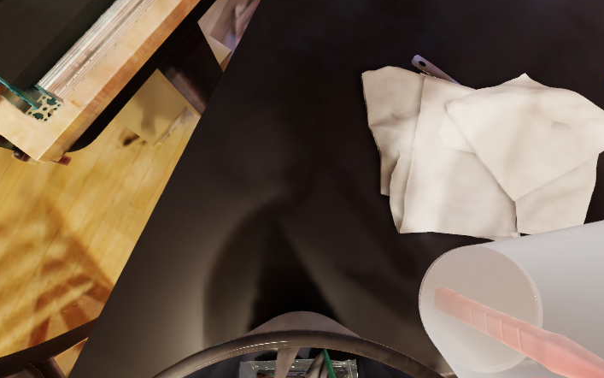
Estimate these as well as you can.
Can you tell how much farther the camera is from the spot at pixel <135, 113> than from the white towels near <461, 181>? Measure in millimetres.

710 millimeters

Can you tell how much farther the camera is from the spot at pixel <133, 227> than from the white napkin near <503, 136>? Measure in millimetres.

779 millimeters

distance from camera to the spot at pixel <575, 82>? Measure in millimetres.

473 millimeters

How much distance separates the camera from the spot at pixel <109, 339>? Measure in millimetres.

436 millimeters

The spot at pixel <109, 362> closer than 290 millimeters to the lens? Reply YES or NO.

NO

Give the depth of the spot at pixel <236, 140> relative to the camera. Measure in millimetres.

466 millimeters

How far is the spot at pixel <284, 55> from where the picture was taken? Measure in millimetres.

482 millimeters

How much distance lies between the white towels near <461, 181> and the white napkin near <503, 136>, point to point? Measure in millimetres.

84 millimeters

